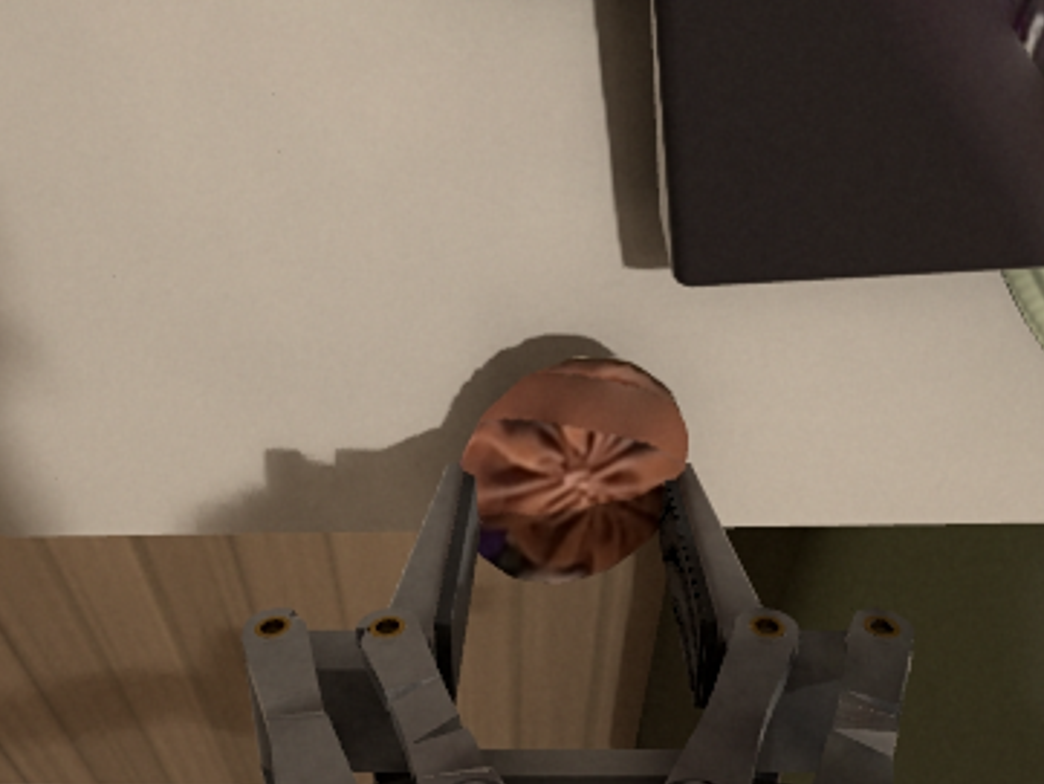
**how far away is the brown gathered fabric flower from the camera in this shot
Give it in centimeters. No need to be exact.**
About 20 cm

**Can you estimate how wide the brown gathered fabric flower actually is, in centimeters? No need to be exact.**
About 5 cm

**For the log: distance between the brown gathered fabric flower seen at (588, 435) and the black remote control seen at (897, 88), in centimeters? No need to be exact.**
About 10 cm

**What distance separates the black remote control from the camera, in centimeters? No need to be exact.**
About 16 cm

